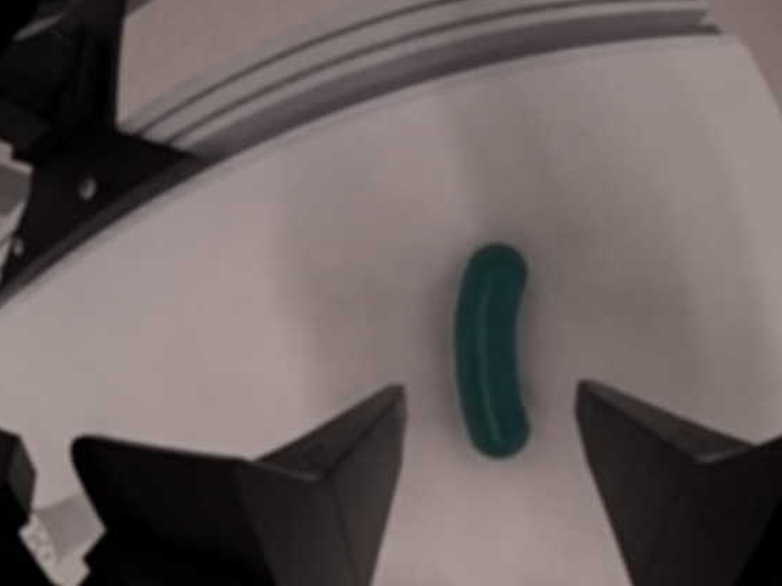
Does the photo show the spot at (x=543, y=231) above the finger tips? Yes.
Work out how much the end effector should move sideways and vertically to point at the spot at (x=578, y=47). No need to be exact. It needs 2 inches to the right and 5 inches up.
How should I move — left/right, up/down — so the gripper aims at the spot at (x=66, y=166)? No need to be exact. Correction is 8 inches to the left and 3 inches up.
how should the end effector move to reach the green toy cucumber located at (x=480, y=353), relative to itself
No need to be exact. Roughly 0 inches to the left, 0 inches up and 1 inch forward.
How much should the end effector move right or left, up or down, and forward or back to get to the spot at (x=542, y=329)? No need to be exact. Estimate: 1 inch to the right, 0 inches up and 2 inches forward.
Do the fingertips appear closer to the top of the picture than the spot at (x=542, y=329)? No.
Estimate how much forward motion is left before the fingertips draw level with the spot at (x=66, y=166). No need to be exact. Approximately 2 inches.
